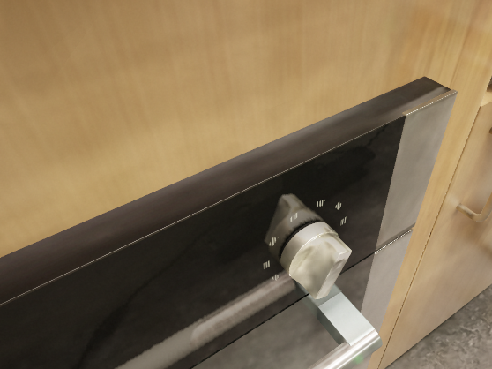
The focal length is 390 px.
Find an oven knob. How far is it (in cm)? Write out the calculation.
Position in the image: (319, 254)
Opposite edges: (292, 234), (336, 278)
Size in pixels = sqrt((336 - 292)**2 + (278 - 234)**2) = 62 px
Real size ~ 3.6 cm
Distance = focal length * real size / size in pixels = 390 * 3.6 / 62 = 22.6 cm
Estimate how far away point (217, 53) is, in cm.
15.6
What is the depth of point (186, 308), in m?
0.203
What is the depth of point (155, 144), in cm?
16.5
